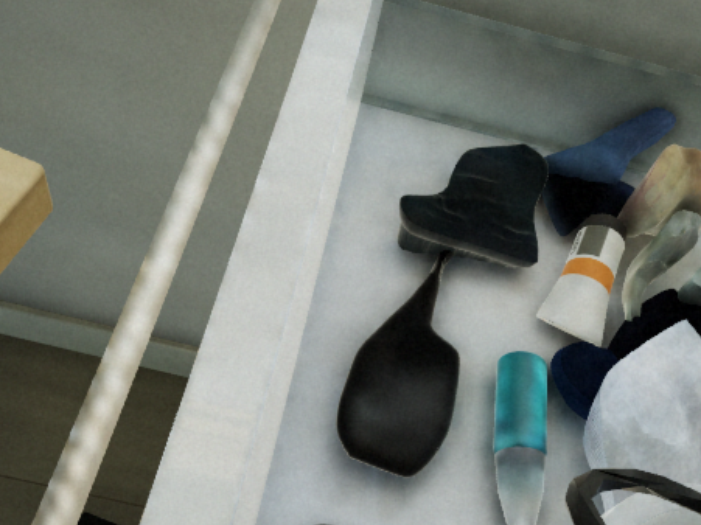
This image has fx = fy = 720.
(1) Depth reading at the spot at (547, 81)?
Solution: around 480 millimetres
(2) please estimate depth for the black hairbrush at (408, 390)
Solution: around 352 millimetres
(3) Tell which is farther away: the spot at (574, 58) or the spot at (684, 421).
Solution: the spot at (574, 58)
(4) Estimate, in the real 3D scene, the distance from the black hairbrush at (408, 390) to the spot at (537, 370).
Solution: around 70 millimetres
